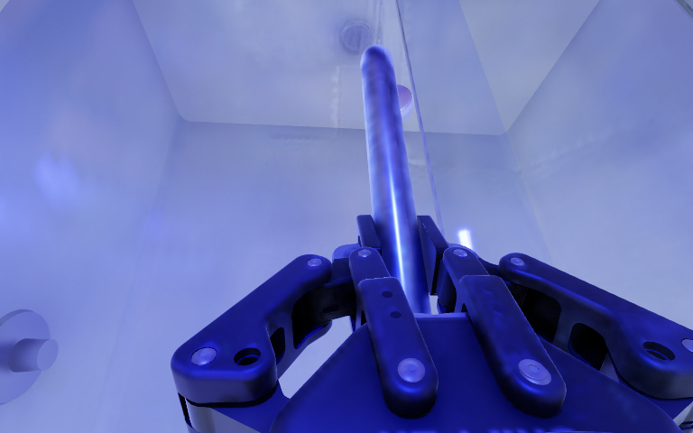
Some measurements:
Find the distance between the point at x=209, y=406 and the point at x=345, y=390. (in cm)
3.1 centimetres

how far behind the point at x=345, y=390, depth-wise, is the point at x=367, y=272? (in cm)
3.8 centimetres

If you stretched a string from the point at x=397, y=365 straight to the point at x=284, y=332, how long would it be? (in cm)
4.3 centimetres

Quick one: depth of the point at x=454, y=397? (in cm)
7.4 centimetres

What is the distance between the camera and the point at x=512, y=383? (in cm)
7.1 centimetres

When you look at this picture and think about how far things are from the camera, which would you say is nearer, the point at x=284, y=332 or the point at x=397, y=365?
the point at x=397, y=365

